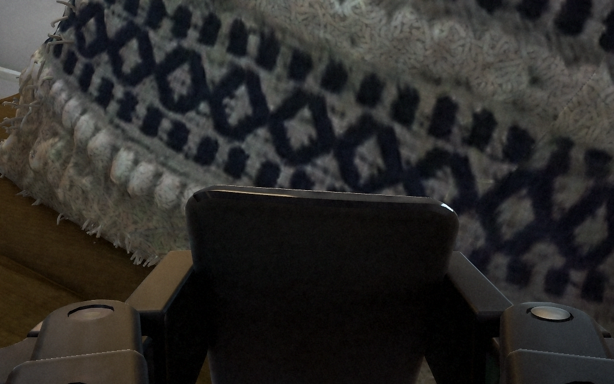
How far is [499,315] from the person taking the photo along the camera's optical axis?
3.41 inches

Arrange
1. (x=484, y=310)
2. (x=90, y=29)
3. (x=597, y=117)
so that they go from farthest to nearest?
(x=90, y=29) → (x=597, y=117) → (x=484, y=310)

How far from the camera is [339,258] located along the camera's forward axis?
0.101 meters

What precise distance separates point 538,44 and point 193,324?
0.266m

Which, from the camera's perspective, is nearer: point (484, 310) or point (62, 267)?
point (484, 310)

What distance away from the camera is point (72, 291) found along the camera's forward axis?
1.355 feet

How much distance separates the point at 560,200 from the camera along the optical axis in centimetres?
33.6

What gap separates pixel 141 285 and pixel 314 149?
26.7cm

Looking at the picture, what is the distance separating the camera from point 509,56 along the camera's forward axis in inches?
12.51

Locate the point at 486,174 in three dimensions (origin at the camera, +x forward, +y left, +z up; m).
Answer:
(0.339, -0.098, 0.009)

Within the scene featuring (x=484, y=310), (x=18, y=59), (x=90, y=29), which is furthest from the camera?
(x=18, y=59)

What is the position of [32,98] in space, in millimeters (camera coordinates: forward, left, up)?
(441, 195, 67)

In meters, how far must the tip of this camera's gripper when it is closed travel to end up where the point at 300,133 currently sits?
0.240

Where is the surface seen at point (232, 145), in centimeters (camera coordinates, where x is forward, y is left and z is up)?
(37.5, 4.5, 2.8)

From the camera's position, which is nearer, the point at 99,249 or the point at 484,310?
the point at 484,310

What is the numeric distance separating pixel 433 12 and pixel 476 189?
98mm

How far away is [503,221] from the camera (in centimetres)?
34.2

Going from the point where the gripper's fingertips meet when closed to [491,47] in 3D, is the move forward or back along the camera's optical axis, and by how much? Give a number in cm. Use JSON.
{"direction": "forward", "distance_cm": 19.1}

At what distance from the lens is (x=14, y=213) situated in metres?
0.441

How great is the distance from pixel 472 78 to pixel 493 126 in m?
0.028

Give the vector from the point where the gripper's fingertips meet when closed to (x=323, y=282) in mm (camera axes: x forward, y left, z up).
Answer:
(-21, -1, 6)

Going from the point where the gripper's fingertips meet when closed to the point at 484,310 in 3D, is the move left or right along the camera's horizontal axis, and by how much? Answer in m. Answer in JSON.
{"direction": "right", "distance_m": 0.023}

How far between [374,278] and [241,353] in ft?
0.114

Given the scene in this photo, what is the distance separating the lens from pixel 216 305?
0.370ft

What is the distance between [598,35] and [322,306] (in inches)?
10.50

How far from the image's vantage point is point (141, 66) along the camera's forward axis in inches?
15.53

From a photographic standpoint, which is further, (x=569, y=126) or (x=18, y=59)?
(x=18, y=59)
